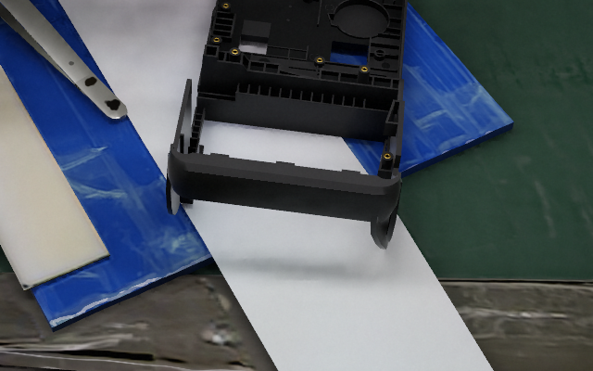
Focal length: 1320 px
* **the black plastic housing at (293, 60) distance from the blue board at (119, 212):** 9.3 cm.
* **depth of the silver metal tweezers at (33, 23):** 50.8 cm.
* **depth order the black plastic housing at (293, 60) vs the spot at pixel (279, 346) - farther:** The black plastic housing at (293, 60).
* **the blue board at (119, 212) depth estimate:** 46.4 cm.
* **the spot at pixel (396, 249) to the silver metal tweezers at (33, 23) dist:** 16.8 cm.
